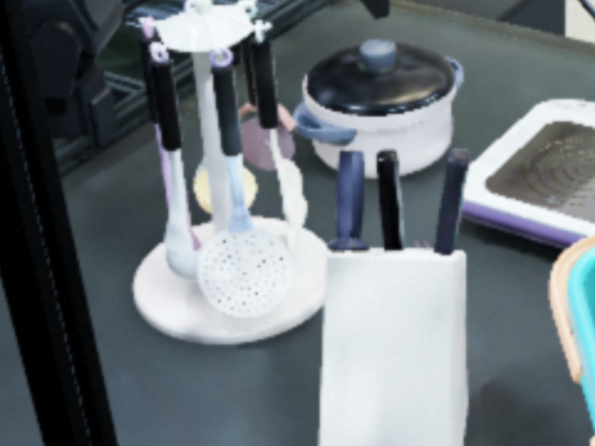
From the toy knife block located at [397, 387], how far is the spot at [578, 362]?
107 millimetres.
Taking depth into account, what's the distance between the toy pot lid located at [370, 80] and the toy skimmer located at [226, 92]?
232 millimetres.
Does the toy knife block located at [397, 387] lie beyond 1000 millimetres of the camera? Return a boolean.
False
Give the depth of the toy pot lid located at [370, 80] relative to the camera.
1032 millimetres.
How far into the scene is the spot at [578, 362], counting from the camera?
659 millimetres.
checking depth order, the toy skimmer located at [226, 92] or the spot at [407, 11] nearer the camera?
The toy skimmer located at [226, 92].
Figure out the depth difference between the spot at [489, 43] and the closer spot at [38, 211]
756 millimetres.
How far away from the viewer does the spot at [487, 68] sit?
1182 millimetres.
